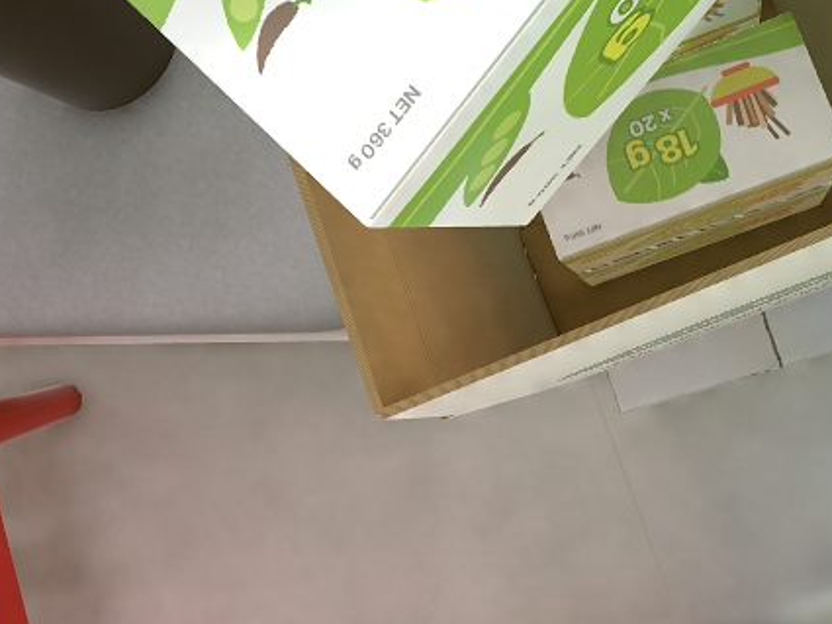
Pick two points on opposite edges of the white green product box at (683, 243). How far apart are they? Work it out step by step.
Actual span ≈ 13.8 cm
Opposite edges: (583, 281), (825, 192)
Span in pixels = √((825 − 583)² + (281 − 192)²) = 258 px
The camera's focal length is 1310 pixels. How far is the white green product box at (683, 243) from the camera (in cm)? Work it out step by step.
Depth = focal length × actual span ÷ span in pixels = 1310 × 13.8 ÷ 258 = 70.1 cm
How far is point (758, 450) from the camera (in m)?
1.112
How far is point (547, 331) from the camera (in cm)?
76.7
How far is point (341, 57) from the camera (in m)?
0.228
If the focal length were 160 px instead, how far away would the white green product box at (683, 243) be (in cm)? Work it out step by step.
Depth = focal length × actual span ÷ span in pixels = 160 × 13.8 ÷ 258 = 8.6 cm
